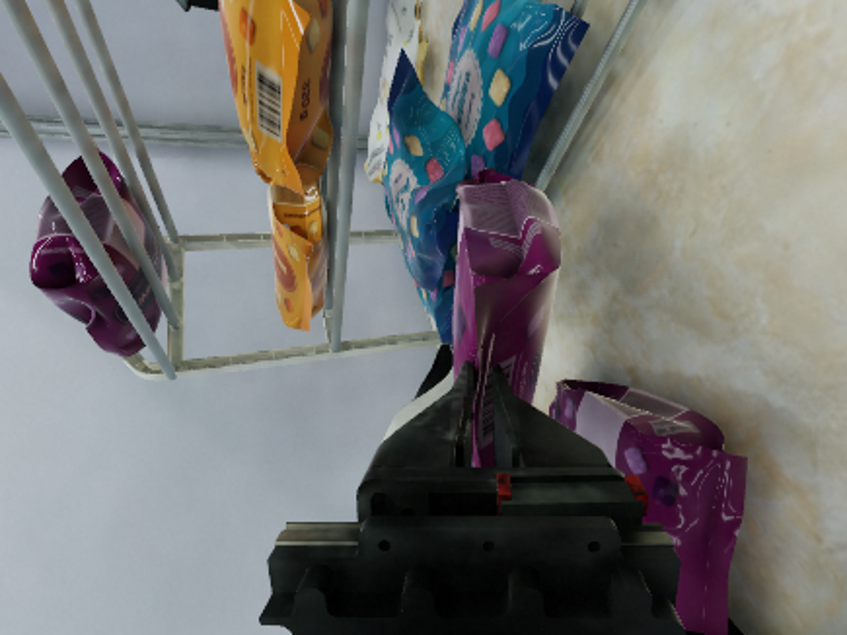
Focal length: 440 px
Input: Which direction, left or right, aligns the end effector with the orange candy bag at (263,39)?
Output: Left
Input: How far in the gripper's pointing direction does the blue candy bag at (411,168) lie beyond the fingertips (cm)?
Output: 29.2 cm
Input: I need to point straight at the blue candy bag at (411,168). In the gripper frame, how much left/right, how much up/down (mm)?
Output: Left by 66 mm / up by 111 mm
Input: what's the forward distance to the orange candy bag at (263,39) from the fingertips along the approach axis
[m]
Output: 0.099 m
